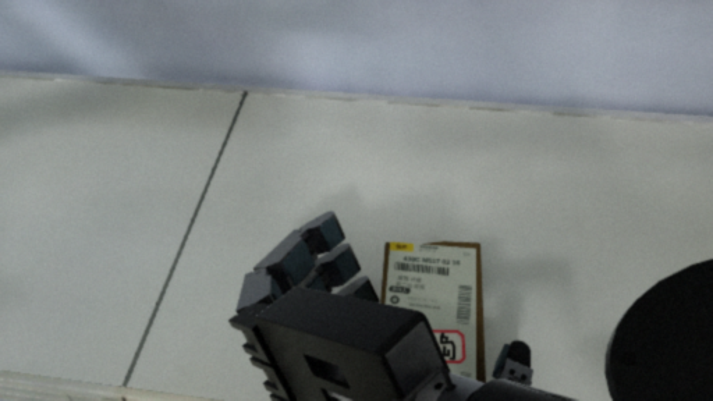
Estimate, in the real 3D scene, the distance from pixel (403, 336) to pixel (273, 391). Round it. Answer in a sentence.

The distance is about 15 cm.

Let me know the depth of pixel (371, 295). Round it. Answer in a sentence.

The camera is 54 cm from pixel (371, 295).

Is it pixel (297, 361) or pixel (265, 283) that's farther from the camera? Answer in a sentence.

The farther one is pixel (265, 283).

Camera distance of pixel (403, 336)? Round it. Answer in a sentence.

I'd estimate 30 cm.

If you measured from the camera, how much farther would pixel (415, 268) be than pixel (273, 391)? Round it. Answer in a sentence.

It's 11 cm farther away.

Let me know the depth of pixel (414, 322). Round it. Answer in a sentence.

The depth is 31 cm.

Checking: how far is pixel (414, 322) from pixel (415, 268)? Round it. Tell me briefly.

roughly 22 cm

